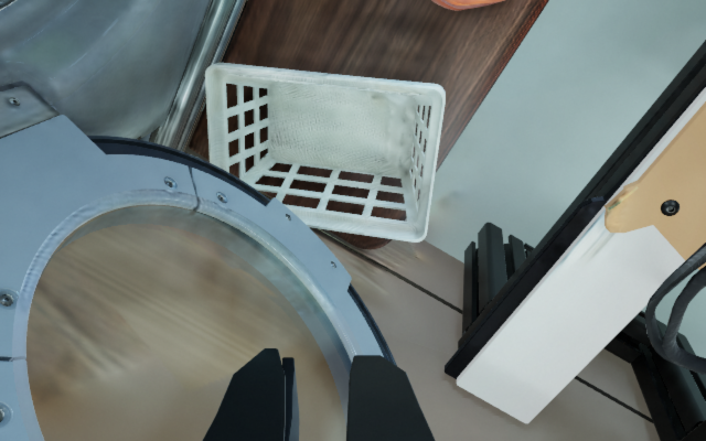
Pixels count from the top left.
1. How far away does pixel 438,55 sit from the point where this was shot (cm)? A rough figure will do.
38 cm
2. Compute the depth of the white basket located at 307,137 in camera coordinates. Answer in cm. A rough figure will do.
42 cm
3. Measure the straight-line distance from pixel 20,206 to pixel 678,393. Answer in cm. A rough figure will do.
46 cm
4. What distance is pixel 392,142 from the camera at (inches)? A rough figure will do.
16 in
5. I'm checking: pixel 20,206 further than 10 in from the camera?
no
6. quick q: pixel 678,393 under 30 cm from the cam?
no
